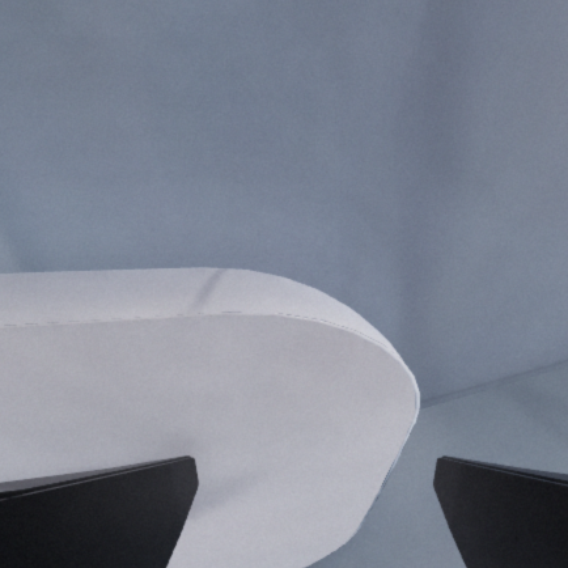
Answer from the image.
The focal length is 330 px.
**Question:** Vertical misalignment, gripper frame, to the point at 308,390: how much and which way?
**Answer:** Up by 2.3 centimeters

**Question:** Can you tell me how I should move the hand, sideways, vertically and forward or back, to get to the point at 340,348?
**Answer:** Right by 0.7 centimeters, up by 3.9 centimeters and forward by 0.5 centimeters

